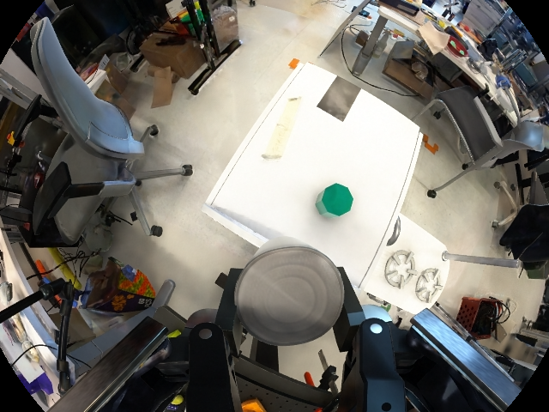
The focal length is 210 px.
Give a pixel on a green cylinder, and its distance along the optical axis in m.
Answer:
[333,202], 0.245 m

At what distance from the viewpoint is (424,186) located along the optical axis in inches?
45.05

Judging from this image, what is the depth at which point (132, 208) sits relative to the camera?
3.615ft

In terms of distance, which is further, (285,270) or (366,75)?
(366,75)

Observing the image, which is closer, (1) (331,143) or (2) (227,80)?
(1) (331,143)

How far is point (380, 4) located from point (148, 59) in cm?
157.0

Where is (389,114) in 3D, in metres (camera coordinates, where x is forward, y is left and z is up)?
(0.307, -0.198, 0.158)

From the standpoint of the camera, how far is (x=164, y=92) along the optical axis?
3.907ft

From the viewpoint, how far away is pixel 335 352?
3.316 feet

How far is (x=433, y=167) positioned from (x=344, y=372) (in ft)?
5.151

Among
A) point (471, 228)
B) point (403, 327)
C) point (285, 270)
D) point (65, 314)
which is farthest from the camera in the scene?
point (471, 228)

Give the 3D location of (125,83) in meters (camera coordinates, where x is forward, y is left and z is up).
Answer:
(1.200, 1.182, 0.971)

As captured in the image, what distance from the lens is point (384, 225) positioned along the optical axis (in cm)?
28.3

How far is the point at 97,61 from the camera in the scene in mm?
840

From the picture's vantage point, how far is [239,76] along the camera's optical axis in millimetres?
1221

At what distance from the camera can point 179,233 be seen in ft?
3.573

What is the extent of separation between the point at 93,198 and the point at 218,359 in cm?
88.2

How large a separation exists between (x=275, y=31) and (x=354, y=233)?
1.751 m

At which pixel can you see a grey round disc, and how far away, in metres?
(276,299), 0.076 metres
